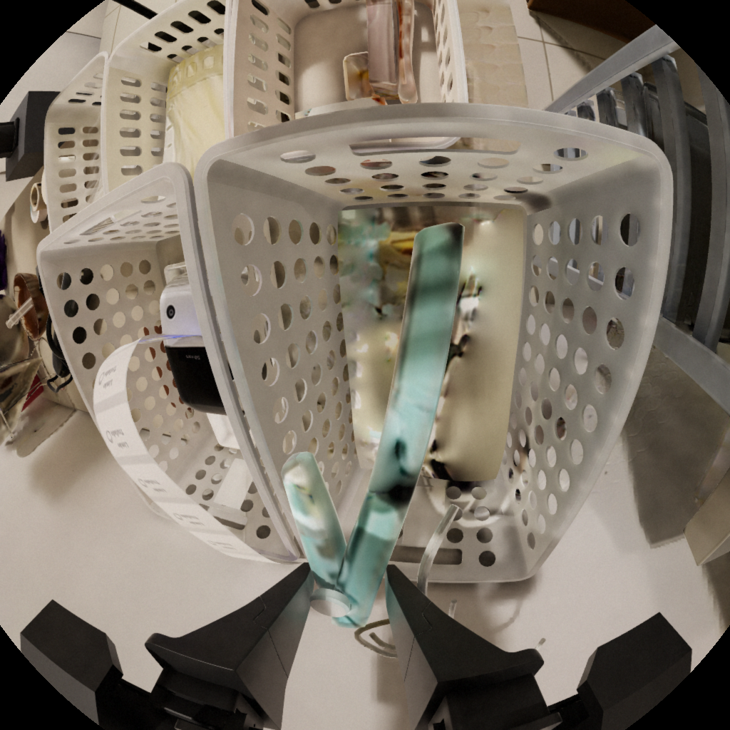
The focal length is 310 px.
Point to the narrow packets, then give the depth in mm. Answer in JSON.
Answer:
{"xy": [394, 77], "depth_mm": 125}

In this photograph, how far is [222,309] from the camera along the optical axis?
120 mm

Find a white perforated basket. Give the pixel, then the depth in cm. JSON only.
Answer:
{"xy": [642, 183], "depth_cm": 7.1}

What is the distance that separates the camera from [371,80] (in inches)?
5.05

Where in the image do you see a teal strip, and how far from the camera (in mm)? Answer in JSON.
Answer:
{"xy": [418, 353], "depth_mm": 85}

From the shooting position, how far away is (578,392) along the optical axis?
142 mm

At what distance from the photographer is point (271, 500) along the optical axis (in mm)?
182

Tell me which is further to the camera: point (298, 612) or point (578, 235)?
point (578, 235)

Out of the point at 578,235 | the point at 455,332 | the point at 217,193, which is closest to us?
the point at 217,193

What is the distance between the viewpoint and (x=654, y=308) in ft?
0.27

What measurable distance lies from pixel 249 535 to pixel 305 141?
294 millimetres

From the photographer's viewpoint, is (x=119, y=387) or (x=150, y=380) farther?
(x=150, y=380)

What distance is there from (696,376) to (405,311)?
37.4cm

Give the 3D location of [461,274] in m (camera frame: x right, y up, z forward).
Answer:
(0.065, 0.061, 0.196)

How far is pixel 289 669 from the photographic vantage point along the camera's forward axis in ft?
0.23

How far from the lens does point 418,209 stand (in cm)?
18.3

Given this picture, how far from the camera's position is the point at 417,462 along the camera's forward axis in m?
0.09

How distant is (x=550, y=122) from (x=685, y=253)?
41.4 centimetres

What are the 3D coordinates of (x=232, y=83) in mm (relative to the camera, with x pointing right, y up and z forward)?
(-71, 151, 105)

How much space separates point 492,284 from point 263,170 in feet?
0.52
